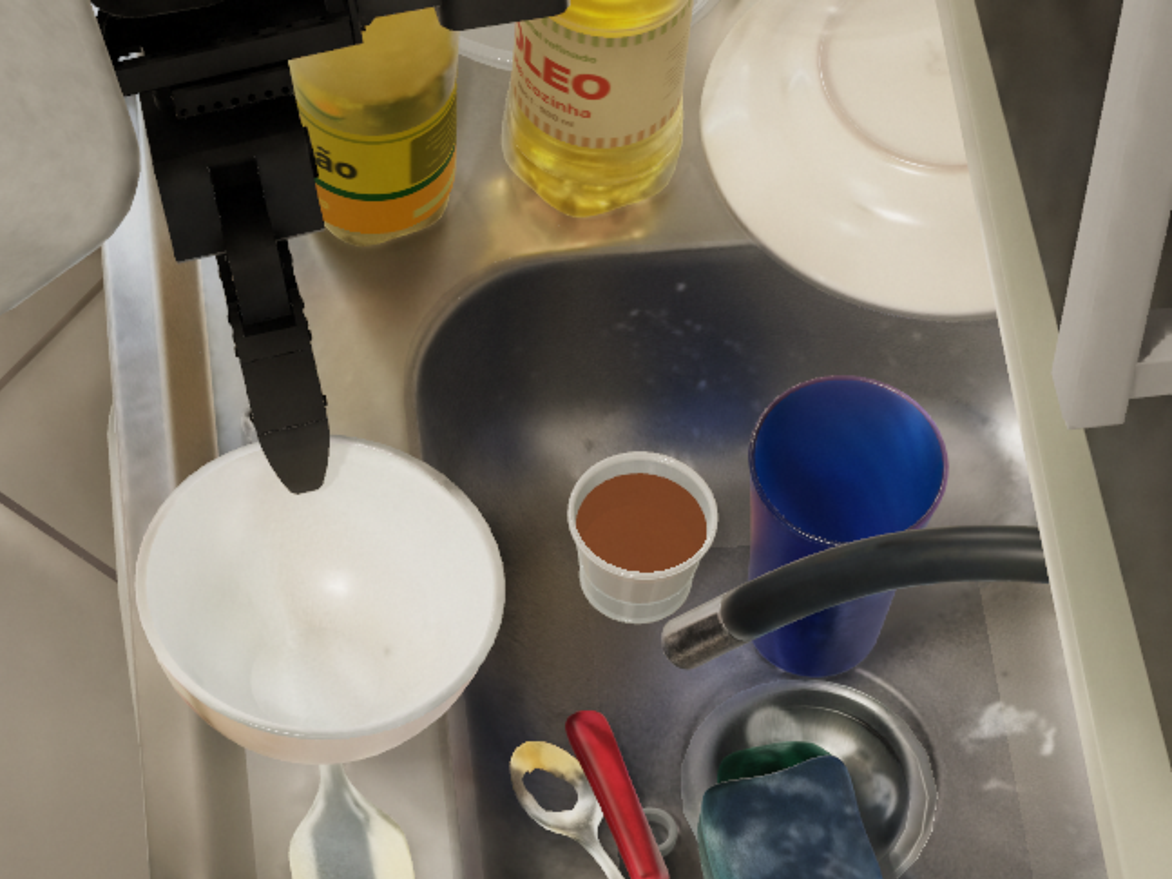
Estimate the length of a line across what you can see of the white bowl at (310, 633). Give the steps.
True size: about 13.5 cm
Opposite edges: (165, 672), (480, 514)
Apparent size = sqrt((480 - 165)^2 + (672 - 514)^2) = 352 px
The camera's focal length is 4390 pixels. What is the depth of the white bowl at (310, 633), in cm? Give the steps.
Depth = focal length * true size / apparent size = 4390 * 13.5 / 352 = 168.4 cm
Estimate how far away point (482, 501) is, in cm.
193.9
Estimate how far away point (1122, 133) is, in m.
0.89
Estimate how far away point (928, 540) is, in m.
1.53
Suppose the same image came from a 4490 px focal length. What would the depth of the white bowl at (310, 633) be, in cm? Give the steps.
Depth = focal length * true size / apparent size = 4490 * 13.5 / 352 = 172.2 cm
